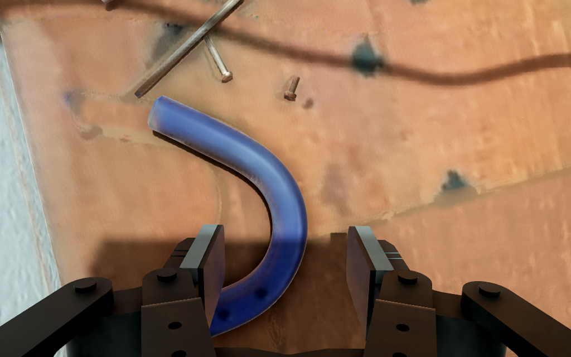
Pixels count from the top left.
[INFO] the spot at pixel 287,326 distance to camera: 18.6 centimeters
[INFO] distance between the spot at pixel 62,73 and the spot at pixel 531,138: 19.6 centimeters
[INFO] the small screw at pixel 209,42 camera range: 17.6 centimeters
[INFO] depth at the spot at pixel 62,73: 17.9 centimeters
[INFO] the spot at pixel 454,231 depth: 18.4 centimeters
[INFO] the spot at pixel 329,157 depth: 18.2 centimeters
